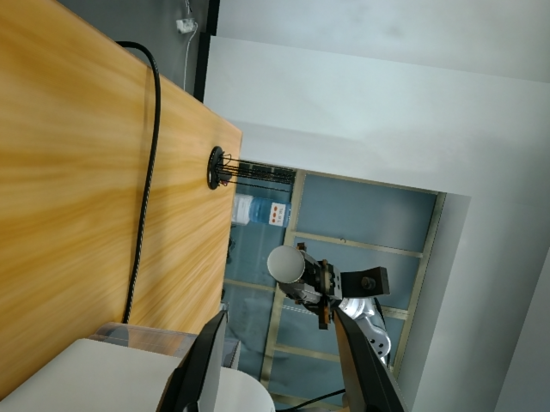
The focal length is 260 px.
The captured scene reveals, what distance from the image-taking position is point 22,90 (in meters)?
0.181

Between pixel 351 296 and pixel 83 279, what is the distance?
0.303 m

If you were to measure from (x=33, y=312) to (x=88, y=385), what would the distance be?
0.080 m

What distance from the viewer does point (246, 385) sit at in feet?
0.842

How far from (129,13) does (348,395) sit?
5.765 ft

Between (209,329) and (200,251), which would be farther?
(200,251)

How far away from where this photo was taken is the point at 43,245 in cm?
21.7

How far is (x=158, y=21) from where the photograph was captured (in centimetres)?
154.4

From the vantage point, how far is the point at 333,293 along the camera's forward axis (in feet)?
0.965

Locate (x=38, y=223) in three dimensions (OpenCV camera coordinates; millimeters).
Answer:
(-192, 14, 210)

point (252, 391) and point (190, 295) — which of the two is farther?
point (190, 295)

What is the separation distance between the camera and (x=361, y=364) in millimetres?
90

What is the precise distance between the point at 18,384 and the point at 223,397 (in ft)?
0.561

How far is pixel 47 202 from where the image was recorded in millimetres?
215

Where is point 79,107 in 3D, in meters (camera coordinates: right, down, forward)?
(-0.174, -0.087, 0.230)

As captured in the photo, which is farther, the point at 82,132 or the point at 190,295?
the point at 190,295

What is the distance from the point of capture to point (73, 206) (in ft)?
0.792
